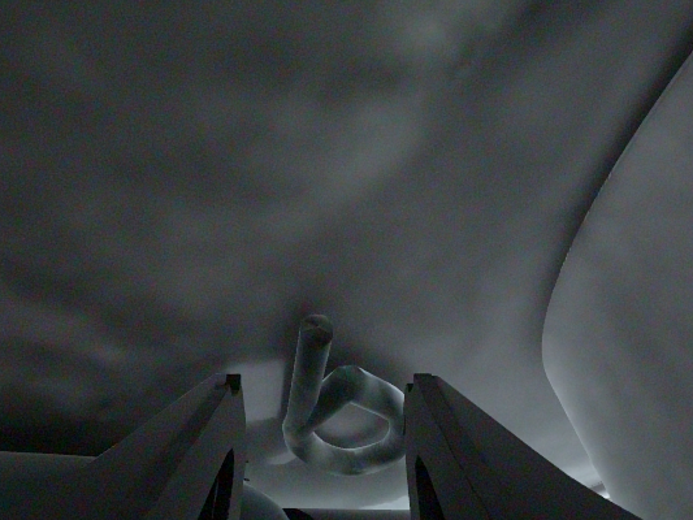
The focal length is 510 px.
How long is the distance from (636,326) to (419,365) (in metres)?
0.050

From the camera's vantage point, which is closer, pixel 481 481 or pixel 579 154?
pixel 481 481

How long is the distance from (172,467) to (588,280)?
0.074 meters

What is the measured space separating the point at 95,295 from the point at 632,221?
80mm

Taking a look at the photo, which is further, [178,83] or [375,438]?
[375,438]

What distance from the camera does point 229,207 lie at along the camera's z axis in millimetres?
68

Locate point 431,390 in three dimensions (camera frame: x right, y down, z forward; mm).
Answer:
(11, 18, 70)

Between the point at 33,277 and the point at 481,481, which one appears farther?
the point at 33,277

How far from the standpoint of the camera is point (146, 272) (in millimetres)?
72

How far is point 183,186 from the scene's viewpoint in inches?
2.48

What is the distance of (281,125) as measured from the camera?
60mm

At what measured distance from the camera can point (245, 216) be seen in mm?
70

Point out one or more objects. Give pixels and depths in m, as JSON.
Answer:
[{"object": "looped rod", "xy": [336, 388], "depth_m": 0.100}]

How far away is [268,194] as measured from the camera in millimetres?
68

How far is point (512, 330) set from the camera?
0.119 m

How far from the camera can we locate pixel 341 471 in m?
0.133

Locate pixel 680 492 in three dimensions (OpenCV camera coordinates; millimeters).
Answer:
(50, 35, 78)

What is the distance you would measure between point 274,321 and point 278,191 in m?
0.030
